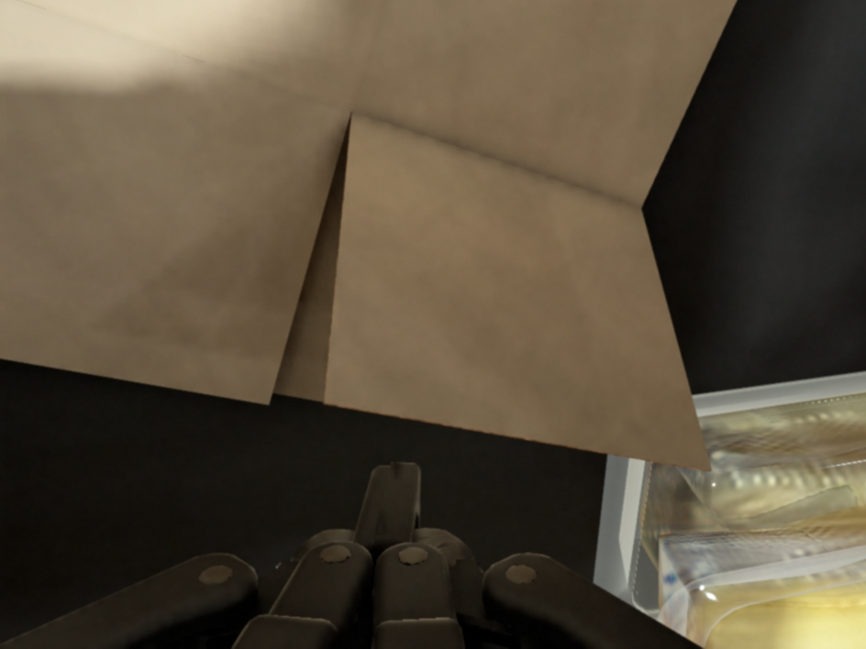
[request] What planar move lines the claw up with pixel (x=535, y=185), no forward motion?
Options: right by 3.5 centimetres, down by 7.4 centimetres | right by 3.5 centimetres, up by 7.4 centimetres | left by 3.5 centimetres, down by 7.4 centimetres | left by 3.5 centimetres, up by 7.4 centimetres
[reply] right by 3.5 centimetres, up by 7.4 centimetres
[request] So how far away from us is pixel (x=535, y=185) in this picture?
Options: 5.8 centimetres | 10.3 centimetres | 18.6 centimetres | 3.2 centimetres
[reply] 18.6 centimetres
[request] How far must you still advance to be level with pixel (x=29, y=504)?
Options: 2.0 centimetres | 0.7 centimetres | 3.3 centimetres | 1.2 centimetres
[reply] 3.3 centimetres
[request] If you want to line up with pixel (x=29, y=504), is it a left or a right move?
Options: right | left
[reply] left
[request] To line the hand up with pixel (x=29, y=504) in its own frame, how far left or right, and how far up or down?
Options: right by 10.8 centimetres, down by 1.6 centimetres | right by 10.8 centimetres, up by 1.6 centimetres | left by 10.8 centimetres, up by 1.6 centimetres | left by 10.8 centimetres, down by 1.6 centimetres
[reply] left by 10.8 centimetres, down by 1.6 centimetres
